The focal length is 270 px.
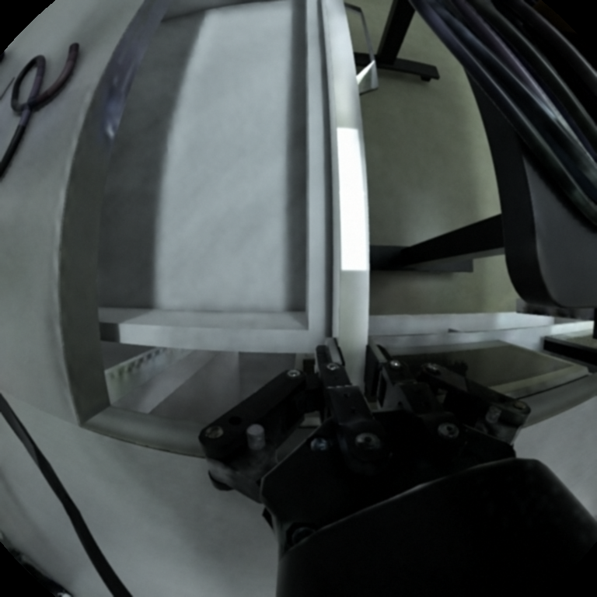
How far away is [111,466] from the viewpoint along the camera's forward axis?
0.366 ft

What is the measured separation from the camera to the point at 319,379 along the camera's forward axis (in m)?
0.117

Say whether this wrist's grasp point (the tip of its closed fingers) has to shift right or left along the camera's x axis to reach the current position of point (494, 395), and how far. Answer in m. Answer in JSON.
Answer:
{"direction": "right", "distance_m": 0.052}

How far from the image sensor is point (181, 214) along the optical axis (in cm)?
29.1

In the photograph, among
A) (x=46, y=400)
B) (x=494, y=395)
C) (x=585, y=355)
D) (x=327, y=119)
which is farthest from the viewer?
(x=585, y=355)

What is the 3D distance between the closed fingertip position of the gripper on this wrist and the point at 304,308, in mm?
133

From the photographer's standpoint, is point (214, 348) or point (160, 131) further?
point (160, 131)

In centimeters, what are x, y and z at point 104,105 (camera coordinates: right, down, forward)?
(-13.4, -13.4, 11.3)

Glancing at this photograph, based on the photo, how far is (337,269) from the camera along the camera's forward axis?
15.3 centimetres

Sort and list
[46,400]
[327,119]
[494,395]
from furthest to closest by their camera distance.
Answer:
1. [327,119]
2. [46,400]
3. [494,395]

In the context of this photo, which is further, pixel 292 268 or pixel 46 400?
pixel 292 268

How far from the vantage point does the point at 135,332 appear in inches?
7.02

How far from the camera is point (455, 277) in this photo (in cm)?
100.7

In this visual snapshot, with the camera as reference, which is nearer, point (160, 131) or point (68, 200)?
point (68, 200)

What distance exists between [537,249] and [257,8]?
22.29 inches

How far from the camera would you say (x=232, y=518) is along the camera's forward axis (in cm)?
11.2

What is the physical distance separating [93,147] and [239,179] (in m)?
0.187

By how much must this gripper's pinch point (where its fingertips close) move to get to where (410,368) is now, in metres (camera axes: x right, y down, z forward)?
(0.149, 0.078, 0.226)

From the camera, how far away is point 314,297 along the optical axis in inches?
6.90

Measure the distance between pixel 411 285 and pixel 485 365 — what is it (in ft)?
2.257

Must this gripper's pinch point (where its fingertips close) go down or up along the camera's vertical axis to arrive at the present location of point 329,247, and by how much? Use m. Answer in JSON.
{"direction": "up", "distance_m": 0.067}

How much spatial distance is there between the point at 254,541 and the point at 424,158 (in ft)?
4.276

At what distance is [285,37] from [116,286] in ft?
1.484

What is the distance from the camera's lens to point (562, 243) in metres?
0.063

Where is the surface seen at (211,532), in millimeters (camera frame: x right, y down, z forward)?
(-54, 145, 113)

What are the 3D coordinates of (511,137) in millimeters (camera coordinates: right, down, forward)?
(81, -61, 65)

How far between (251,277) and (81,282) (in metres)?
0.187
